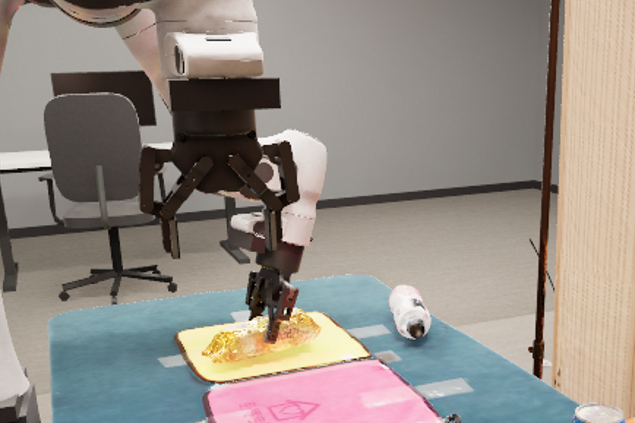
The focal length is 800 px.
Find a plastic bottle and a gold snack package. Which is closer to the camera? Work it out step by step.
Plastic bottle: pixel (404, 297), depth ≈ 147.8 cm
Gold snack package: pixel (224, 349), depth ≈ 129.6 cm
Comparison: 129.6 < 147.8
Closer: gold snack package
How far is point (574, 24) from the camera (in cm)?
207.1
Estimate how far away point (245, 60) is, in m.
0.64
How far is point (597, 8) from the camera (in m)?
1.94
